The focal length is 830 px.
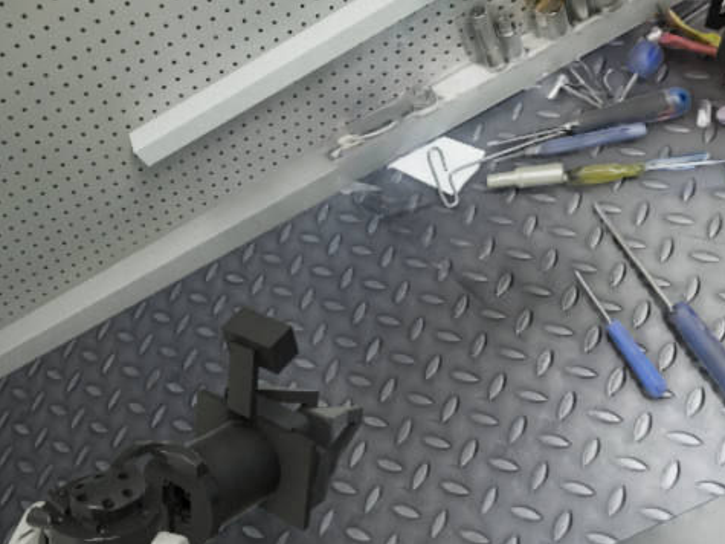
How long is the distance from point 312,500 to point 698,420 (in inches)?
13.21

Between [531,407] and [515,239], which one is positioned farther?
[515,239]

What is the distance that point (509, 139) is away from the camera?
868mm

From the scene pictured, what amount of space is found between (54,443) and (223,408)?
0.440 m

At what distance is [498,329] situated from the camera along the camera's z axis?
78.9 centimetres

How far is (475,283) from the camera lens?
0.820m

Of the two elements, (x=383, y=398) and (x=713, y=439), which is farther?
(x=383, y=398)

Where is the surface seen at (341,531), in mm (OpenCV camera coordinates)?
(-19, 235, 754)

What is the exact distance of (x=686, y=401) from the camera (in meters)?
0.693

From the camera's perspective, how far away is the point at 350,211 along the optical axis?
919mm

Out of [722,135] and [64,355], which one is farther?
[64,355]

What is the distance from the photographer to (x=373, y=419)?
792 mm

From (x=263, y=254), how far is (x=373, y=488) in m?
0.305

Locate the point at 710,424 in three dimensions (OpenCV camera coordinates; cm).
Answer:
(28.8, 12.6, 67.7)

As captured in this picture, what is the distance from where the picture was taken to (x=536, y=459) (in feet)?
2.357

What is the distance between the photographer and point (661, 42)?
33.01 inches

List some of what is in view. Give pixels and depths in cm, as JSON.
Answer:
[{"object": "white paper sheet", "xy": [449, 150], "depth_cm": 90.1}, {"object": "yellow screwdriver", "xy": [574, 178], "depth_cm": 81.1}, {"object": "dark grey handled screwdriver", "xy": [669, 98], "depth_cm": 79.8}]

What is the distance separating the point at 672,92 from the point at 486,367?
325 millimetres
